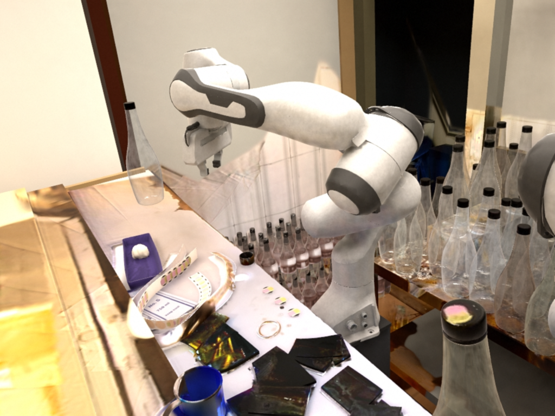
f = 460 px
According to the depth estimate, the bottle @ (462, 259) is 4.2 ft from the camera.
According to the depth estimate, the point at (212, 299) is 2.7 ft from the camera.
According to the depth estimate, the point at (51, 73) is 4.7 ft from the camera.
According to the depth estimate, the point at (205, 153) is 3.6 ft from the camera.
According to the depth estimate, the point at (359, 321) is 4.0 ft from the camera.
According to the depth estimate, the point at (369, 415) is 1.9 ft from the camera.
